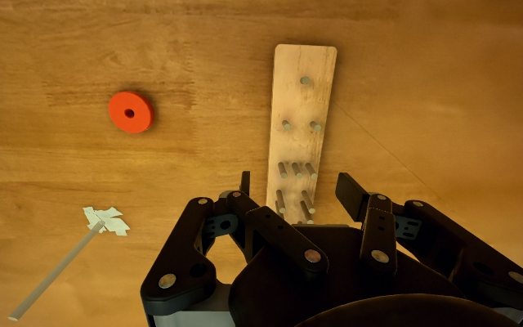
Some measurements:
does the wooden peg board located at (291, 92) fall within 6.9 inches of gripper tips
(yes/no)

Yes

distance left right from fingers to point (204, 110) in inches?

left by 3.1

Would the gripper have to move left or right to meet point (432, 172)?

right

how far from point (47, 175) are the gripper tips right now
Use inches. Just the number.

10.1

Does the TCP fall short of point (432, 172) after 4 inches along its heading? (yes/no)

No

Compute the up-down displacement of point (204, 110) from the gripper's pointing axis in the gripper frame. Use inches.

up by 2.0

